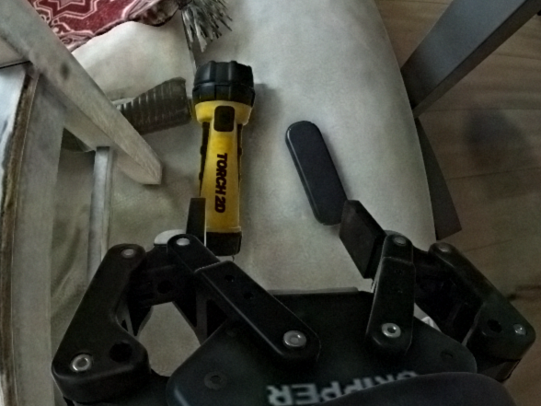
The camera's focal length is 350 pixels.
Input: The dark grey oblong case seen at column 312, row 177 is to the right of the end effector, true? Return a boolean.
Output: True
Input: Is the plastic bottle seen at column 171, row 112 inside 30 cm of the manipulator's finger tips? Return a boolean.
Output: True
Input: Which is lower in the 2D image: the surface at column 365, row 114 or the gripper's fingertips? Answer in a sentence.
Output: In the 2D image, the gripper's fingertips appear lower than the surface at column 365, row 114.
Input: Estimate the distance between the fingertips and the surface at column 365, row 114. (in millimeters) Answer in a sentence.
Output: The gap between the jaw tips and the surface at column 365, row 114 is about 251 mm.
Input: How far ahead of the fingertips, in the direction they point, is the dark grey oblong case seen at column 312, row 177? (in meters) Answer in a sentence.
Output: Counting only the direction the gripper points, the dark grey oblong case seen at column 312, row 177 is ahead of the jaw tips by 0.159 m.
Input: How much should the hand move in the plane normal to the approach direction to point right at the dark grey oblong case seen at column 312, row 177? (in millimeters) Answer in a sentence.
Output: To line the gripper up with the dark grey oblong case seen at column 312, row 177 in its own frame, it should move 68 mm to the right and 45 mm down.
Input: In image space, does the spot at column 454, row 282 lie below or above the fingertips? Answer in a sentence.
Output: In the camera image, the spot at column 454, row 282 is below the fingertips.
